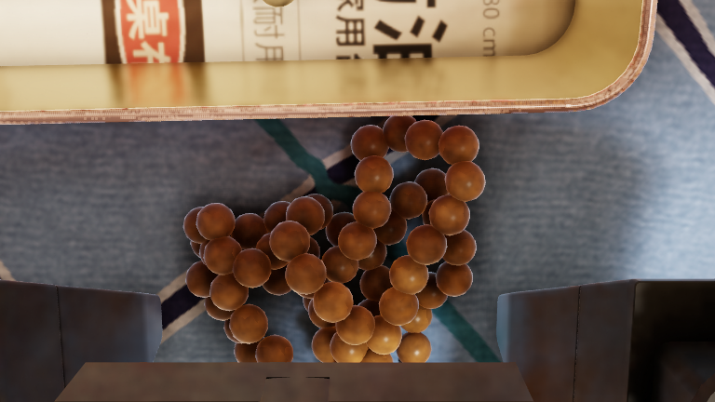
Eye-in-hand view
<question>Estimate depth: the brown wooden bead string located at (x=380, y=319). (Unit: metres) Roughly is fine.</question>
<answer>Approximately 0.18 m.</answer>
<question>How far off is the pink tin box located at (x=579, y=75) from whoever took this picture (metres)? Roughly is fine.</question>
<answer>I'd estimate 0.15 m.</answer>
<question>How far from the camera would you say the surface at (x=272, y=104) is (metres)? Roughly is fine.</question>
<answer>Roughly 0.14 m.</answer>
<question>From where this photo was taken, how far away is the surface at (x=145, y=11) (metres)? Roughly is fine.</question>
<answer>Roughly 0.18 m from the viewpoint.</answer>
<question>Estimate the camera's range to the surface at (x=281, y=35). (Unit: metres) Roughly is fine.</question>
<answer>Around 0.18 m.</answer>
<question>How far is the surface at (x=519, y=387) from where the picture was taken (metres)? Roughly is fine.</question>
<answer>The surface at (x=519, y=387) sits about 0.09 m away.</answer>
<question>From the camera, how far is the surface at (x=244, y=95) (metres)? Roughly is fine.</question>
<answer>Its depth is about 0.15 m.</answer>
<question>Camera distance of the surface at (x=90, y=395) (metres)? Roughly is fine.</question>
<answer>The depth is 0.09 m.</answer>
